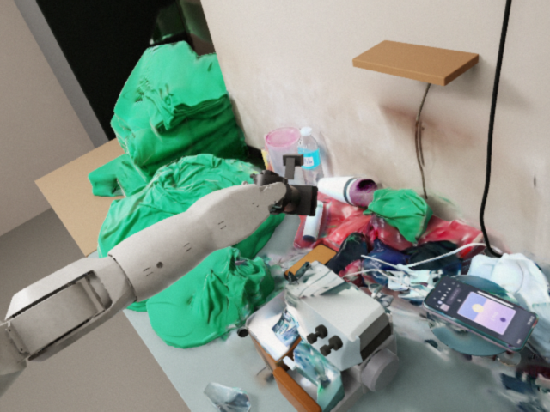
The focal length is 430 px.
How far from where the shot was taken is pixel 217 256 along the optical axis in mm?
1049

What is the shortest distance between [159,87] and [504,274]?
3.797 ft

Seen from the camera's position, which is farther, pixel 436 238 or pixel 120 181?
pixel 120 181

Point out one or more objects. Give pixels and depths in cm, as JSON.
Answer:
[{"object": "black phone", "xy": [456, 293], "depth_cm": 77.0}, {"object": "sewing machine", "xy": [349, 342], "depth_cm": 69.6}, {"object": "white tapered container", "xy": [327, 184], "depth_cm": 116.5}]

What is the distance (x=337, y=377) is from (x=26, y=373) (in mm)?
1768

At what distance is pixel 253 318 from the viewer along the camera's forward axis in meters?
0.888

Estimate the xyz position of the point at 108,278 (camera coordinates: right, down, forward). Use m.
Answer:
(-0.252, 0.110, 0.638)

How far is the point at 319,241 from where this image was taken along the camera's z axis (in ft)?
3.690

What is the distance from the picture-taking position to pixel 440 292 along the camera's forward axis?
2.552 feet

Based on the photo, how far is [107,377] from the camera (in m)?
1.823

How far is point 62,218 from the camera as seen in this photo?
1.490 meters

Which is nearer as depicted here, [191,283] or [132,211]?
[191,283]

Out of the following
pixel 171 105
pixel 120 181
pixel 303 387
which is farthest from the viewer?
pixel 120 181

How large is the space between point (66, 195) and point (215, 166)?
75.5 cm

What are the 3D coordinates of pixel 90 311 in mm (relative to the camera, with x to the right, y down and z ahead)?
(-273, 156, 623)

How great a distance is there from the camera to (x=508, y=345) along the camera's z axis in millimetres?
682

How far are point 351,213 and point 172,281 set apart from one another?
0.577m

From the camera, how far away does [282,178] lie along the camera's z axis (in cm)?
82.9
